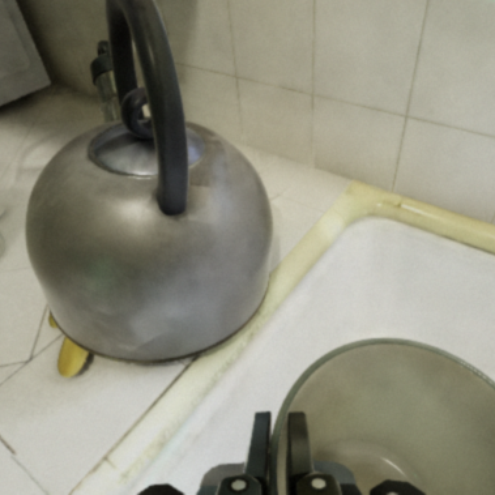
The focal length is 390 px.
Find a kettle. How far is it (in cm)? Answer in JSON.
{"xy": [111, 240], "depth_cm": 23.6}
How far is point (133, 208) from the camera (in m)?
0.24
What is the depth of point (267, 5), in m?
0.41
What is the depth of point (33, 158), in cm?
54.1
